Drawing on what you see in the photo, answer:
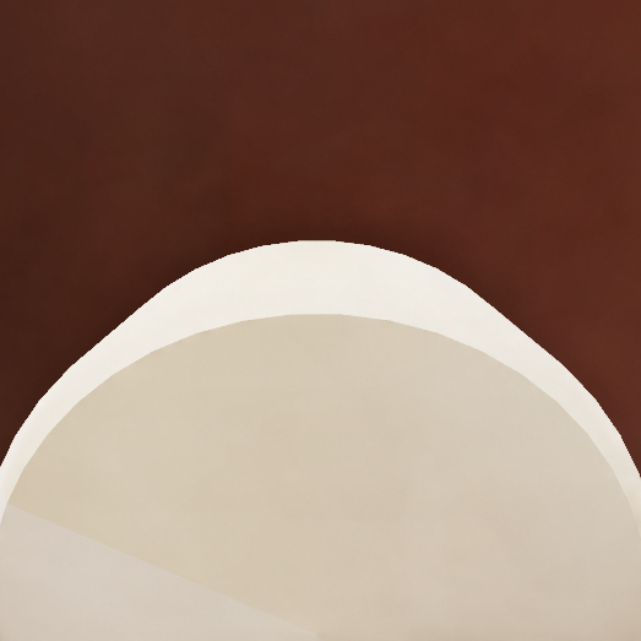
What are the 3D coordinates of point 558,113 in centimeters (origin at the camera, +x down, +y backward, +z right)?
(-2.8, -10.0, 3.2)

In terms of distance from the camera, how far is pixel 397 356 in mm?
45

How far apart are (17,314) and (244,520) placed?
0.071 metres

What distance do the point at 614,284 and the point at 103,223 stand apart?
0.074 metres

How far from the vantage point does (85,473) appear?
4.7 centimetres

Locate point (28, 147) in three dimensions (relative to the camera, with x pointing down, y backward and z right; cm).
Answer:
(-2.4, -10.0, -4.0)

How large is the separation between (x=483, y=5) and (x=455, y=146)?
1.8cm

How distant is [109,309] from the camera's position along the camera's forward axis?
105mm

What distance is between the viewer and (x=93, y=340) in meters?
0.106

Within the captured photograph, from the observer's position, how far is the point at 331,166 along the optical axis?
0.101m

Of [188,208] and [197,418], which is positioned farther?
[188,208]

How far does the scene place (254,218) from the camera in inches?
4.02

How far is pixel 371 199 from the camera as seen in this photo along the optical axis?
0.334 feet

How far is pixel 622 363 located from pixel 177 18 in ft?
0.262

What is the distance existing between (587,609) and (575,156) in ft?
0.227

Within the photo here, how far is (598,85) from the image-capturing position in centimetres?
9.9

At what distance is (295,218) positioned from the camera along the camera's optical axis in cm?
10.2

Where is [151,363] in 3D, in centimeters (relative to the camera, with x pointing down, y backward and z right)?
(0.3, -4.5, -1.1)
